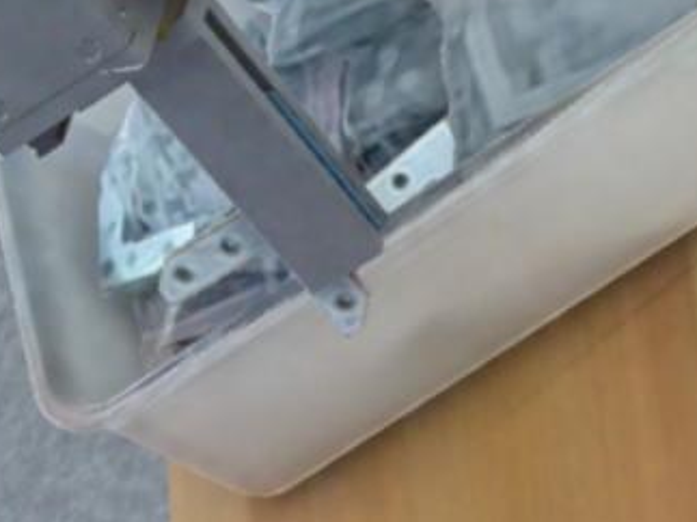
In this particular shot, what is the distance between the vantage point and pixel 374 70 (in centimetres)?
90.2

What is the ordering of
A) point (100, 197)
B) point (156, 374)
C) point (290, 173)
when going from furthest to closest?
point (100, 197) > point (156, 374) > point (290, 173)

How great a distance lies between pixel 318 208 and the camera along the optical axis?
0.762 m

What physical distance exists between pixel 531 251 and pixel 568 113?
62 millimetres

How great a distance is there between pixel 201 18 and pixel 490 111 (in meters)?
0.166

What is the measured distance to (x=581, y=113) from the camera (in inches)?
32.00

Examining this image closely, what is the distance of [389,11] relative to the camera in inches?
35.49

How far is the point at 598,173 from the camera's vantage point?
842 millimetres

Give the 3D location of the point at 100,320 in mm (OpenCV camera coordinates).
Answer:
(-75, 18, 929)

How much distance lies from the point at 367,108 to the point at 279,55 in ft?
0.114

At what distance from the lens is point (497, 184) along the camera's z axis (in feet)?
2.736

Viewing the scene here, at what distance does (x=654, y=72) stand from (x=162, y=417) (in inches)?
6.85

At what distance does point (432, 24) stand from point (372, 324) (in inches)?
3.70

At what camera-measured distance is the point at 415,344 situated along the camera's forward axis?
879 millimetres

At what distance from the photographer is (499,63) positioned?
875 millimetres

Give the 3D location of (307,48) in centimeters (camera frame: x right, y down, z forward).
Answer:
(-1.2, -6.2, 90.3)

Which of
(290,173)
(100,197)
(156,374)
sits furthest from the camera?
(100,197)

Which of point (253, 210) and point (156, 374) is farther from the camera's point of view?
point (156, 374)

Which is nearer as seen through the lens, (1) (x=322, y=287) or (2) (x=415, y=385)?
(1) (x=322, y=287)

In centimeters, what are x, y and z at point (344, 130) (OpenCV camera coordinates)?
(-0.1, -3.8, 89.9)

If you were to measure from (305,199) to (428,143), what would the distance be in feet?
0.406

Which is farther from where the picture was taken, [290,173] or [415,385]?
[415,385]

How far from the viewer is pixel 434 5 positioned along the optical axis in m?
0.891
